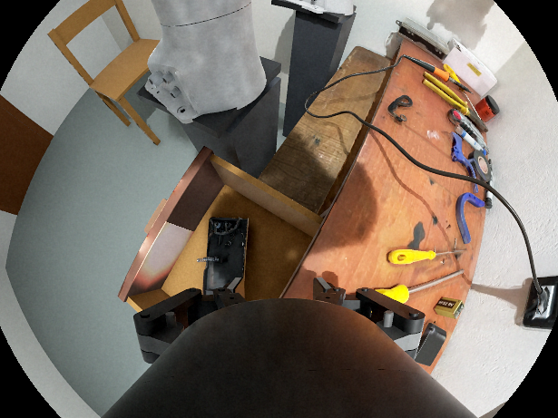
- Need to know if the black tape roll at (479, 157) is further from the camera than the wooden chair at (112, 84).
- No.
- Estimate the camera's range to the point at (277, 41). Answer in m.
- Approx. 0.726 m.
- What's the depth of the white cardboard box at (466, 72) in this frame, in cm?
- Approx. 33.6 cm.
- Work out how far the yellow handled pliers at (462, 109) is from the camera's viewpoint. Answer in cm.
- Approx. 30.8 cm.
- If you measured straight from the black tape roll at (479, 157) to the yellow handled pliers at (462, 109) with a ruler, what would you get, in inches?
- Approx. 5.2 in.
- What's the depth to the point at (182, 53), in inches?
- Approx. 6.6 in.
